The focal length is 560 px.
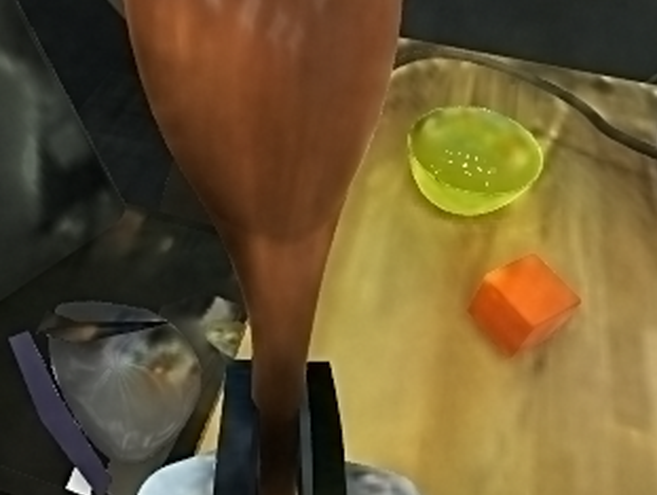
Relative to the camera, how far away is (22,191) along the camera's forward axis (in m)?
0.669

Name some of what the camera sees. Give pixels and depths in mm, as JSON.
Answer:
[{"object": "yellow green bowl", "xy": [480, 163], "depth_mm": 580}, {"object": "orange toy block", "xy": [514, 292], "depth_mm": 429}, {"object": "brown wooden spoon", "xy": [250, 125], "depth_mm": 70}]

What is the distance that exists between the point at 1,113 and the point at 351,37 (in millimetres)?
703

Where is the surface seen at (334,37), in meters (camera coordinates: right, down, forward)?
(0.000, -0.026, 0.069)

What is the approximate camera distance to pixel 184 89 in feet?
0.220

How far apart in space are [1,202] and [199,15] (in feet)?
2.336

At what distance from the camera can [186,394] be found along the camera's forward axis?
0.569 metres

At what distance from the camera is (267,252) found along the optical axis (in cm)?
8.3

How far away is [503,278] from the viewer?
17.21 inches

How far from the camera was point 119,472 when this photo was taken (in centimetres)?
54.5

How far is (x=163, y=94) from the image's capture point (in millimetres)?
68

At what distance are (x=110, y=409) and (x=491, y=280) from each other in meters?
0.391

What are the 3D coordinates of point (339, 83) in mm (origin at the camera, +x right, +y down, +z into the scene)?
(1, -21, 72)

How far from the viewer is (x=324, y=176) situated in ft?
0.258
